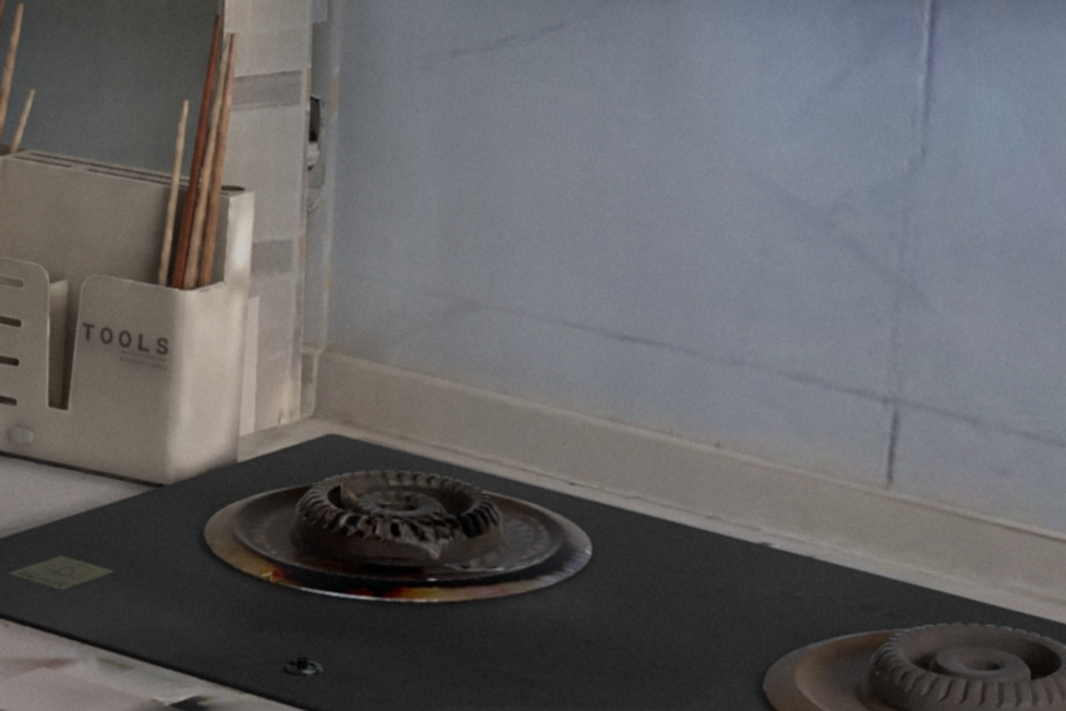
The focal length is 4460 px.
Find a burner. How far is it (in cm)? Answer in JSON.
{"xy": [419, 507], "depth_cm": 260.1}
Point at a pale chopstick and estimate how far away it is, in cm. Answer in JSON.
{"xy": [171, 203], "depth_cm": 271.4}
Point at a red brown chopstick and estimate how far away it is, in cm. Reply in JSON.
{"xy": [179, 262], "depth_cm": 271.1}
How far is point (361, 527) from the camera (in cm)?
254.7
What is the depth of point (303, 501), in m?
2.59
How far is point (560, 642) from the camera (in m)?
2.45
